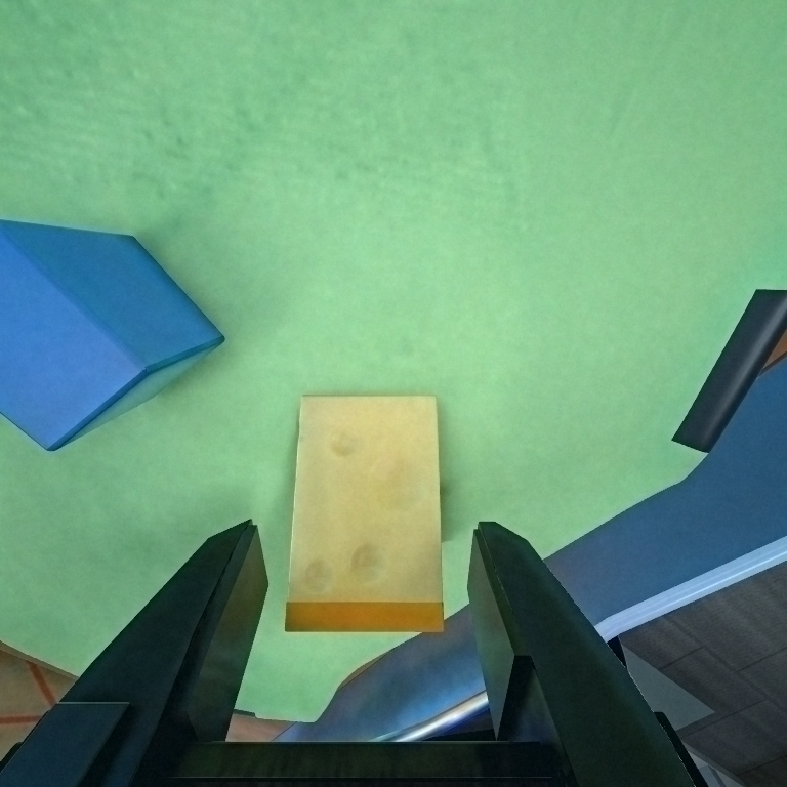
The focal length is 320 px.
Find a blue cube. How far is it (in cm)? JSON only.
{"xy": [63, 294], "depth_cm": 5.1}
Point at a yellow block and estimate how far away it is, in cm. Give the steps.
Position in the image: (390, 563)
Opposite edges: (364, 394), (364, 632)
Size in pixels = 632 - 394 = 238 px
Real size ~ 5.5 cm
Distance = focal length * real size / size in pixels = 320 * 5.5 / 238 = 7.4 cm
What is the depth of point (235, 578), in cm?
6.5
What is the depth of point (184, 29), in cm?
6.1
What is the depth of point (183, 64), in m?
0.06
